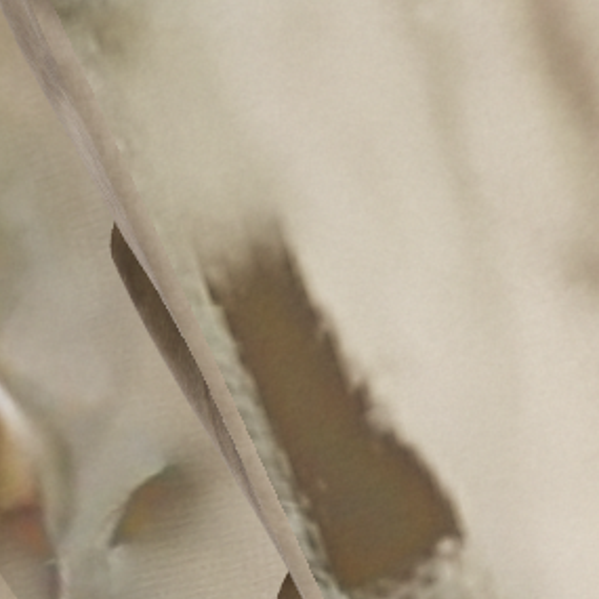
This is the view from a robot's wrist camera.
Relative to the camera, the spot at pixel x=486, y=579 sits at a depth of 19.8 centimeters.
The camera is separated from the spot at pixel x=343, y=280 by 17.4 centimeters.
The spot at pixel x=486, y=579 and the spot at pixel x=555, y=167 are 5.8 centimeters apart.
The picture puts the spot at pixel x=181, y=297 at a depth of 17.5 centimeters.
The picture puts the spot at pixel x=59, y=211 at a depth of 46.3 centimeters.
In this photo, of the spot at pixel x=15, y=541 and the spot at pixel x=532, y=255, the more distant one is the spot at pixel x=15, y=541.
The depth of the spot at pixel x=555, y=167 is 17.5 centimeters.
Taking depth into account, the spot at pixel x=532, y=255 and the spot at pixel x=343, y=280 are 2.4 centimeters apart.
